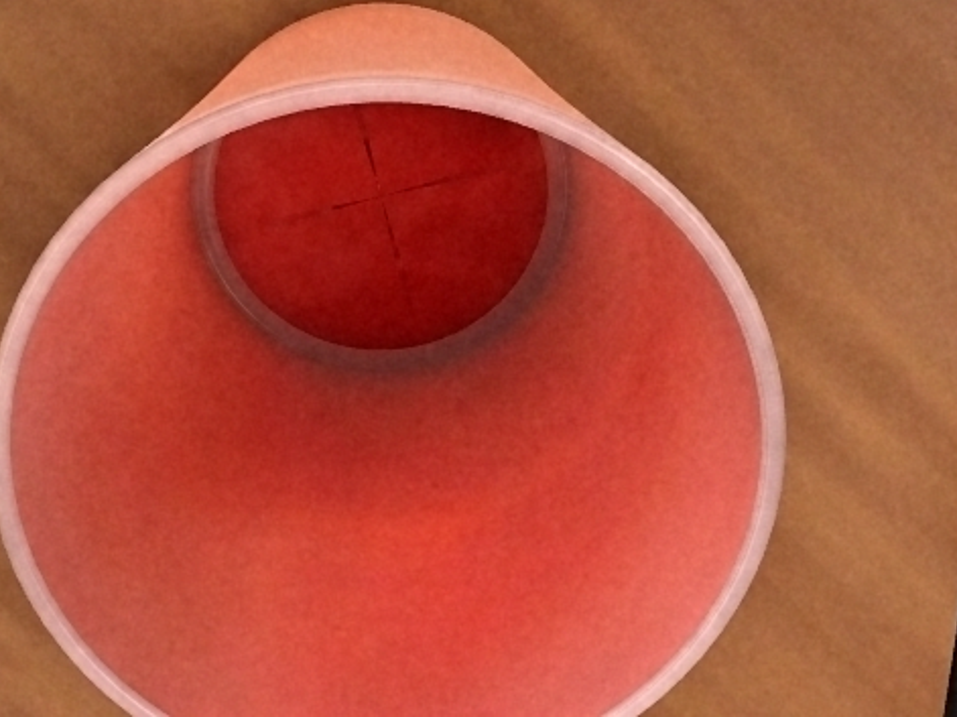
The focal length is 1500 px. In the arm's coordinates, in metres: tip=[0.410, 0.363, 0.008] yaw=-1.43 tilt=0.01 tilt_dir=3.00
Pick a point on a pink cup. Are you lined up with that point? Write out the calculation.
Pink cup: at (496, 317)
Going straight down, the gripper lands at: (379, 212)
Offset right in the picture ≈ 0.010 m
Offset up in the picture ≈ -0.010 m
Picture right, in the arm's axes = (cos(yaw), sin(yaw)) = (cos(-1.43), sin(-1.43)) = (0.140, -0.990)
Picture up, in the arm's axes = (-sin(yaw), cos(yaw)) = (0.990, 0.140)
Move = offset right · picture right + offset up · picture up = 0.010 · (0.140, -0.990) + (-0.010) · (0.990, 0.140) = (-0.009, -0.011) m
New position = tip + move = (0.410, 0.363) + (-0.009, -0.011) = (0.401, 0.352) m
Length of the move = √((-0.009)² + (-0.011)²) = 0.014 m
Lined up (within 0.02 m)? 0.014 < 0.02, so yes
